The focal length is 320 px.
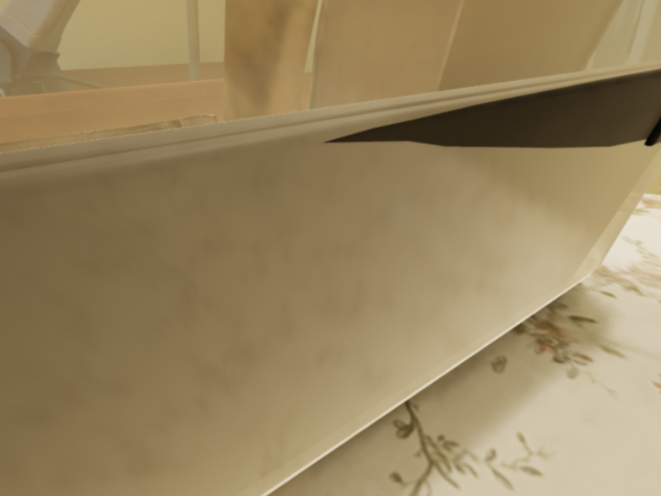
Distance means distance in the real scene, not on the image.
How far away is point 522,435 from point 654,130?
0.444 ft

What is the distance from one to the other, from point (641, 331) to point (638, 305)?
0.030 m

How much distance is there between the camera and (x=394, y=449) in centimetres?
12.6

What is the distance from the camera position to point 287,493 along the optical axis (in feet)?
0.376

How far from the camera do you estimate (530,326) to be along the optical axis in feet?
0.602

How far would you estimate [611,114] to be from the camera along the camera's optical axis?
4.12 inches

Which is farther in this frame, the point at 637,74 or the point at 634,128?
the point at 634,128

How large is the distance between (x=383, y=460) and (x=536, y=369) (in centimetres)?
9.0

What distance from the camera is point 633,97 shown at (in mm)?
107

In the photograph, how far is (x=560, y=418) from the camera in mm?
131

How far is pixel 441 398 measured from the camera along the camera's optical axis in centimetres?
14.6

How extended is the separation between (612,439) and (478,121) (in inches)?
5.47

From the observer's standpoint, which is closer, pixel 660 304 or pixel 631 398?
pixel 631 398

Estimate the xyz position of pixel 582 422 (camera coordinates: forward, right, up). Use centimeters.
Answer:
(12.9, 10.5, -7.3)

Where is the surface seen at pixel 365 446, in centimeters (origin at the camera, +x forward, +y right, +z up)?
(12.8, 1.5, -8.2)

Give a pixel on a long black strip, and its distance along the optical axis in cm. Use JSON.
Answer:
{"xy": [659, 106], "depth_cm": 12.4}

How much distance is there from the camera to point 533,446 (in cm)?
12.1

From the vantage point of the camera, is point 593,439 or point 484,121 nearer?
point 484,121
